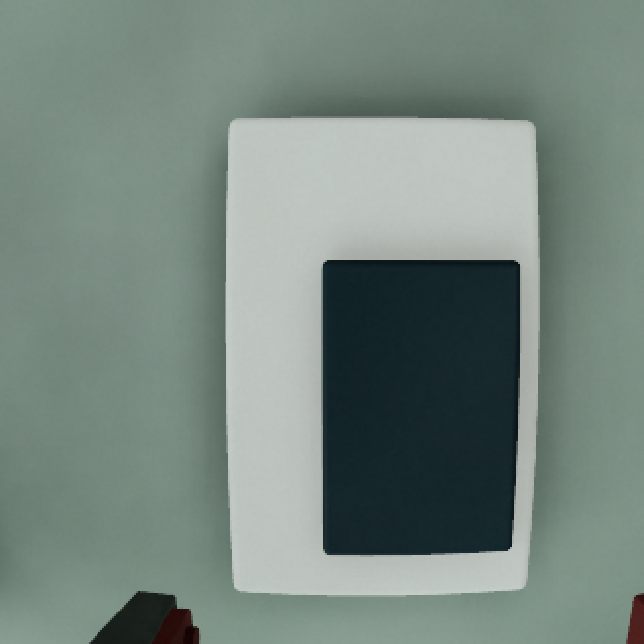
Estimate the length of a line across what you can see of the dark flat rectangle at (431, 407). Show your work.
Real size ≈ 4.0 cm
Endpoints: (321, 407), (517, 407)
Size in pixels = 517 − 321 = 196 px
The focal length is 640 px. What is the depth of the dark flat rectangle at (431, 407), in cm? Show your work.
Distance = focal length × real size ÷ size in pixels = 640 × 4.0 ÷ 196 = 13.1 cm
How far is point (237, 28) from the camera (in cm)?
16.0
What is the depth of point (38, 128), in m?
0.159
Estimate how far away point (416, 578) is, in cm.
12.8
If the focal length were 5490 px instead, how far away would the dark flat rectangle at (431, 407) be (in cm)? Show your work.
Distance = focal length × real size ÷ size in pixels = 5490 × 4.0 ÷ 196 = 112.0 cm
